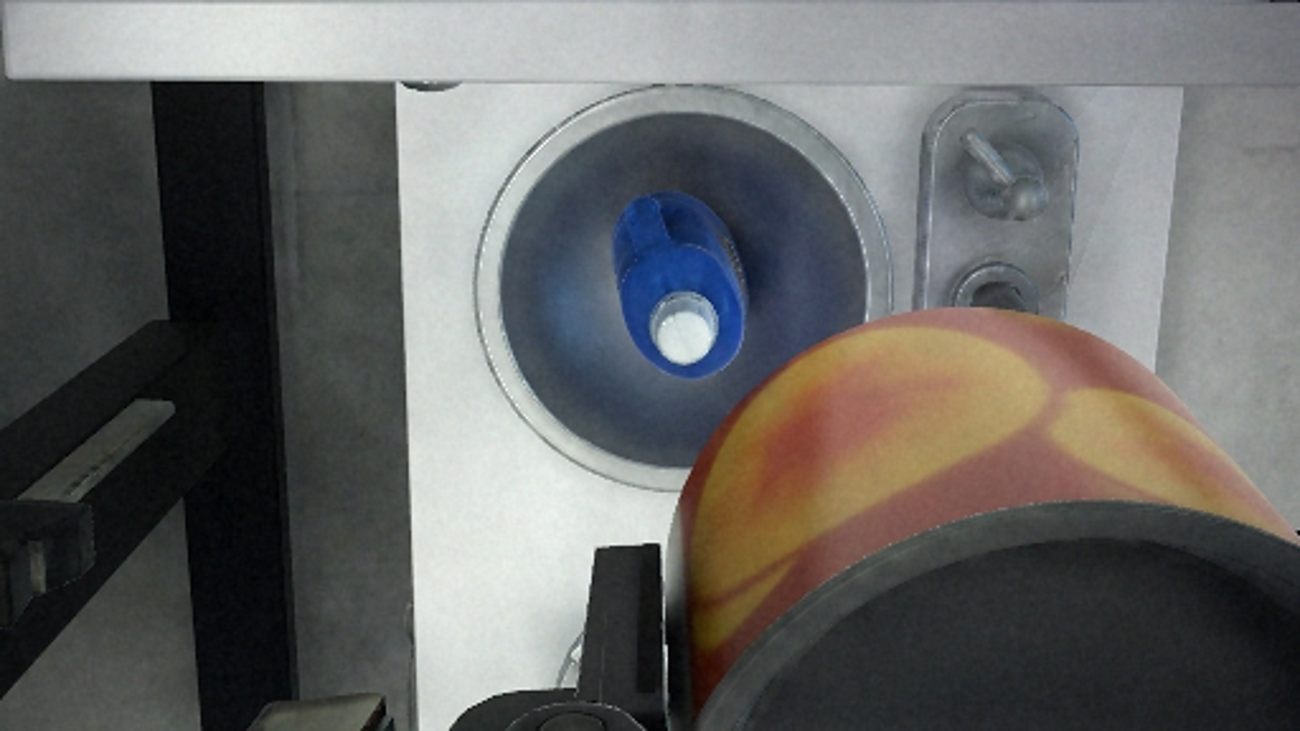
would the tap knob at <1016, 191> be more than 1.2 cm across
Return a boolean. True
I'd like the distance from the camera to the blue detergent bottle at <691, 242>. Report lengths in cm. Approx. 59.5 cm
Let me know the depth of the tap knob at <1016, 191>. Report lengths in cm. Approx. 53.7 cm
